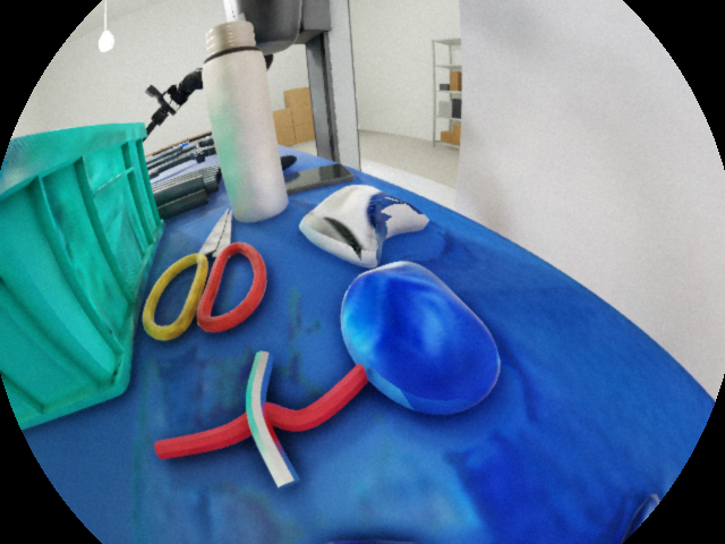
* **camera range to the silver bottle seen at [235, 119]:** 7 in
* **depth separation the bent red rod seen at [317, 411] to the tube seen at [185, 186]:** 8 in
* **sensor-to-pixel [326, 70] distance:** 23 in
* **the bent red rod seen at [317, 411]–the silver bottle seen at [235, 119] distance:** 9 in
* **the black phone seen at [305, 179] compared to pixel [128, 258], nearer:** pixel [128, 258]
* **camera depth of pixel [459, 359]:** 4 in
